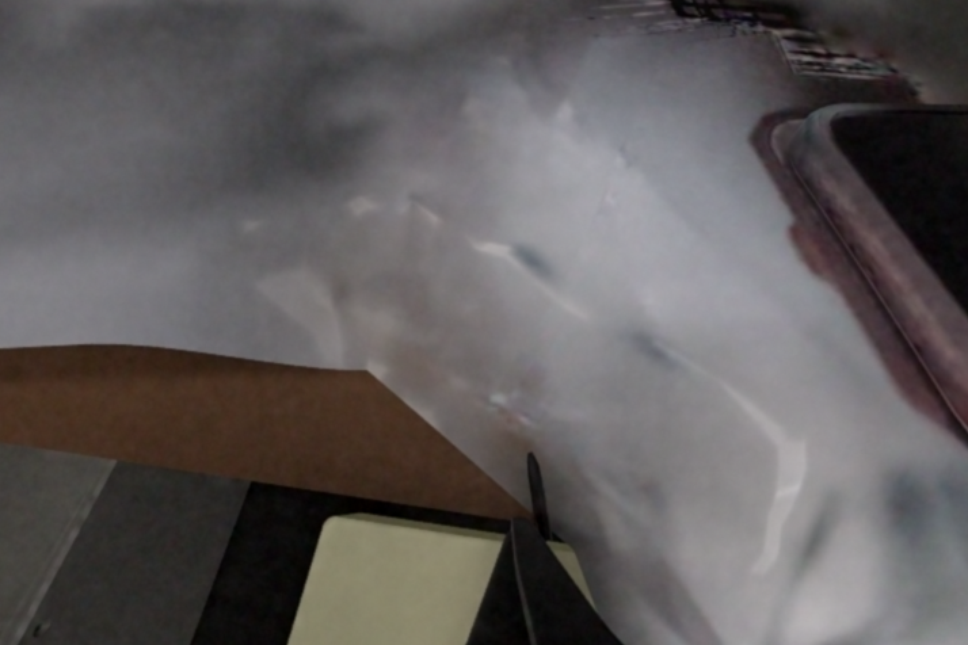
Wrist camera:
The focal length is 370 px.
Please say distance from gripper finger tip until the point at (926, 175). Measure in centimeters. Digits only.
11.7
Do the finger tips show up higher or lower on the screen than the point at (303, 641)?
higher
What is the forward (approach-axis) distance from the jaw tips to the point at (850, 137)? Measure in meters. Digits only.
0.028
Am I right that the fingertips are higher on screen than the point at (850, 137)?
no
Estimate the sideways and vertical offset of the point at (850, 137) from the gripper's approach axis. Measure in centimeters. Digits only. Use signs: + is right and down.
[7.9, -8.2]
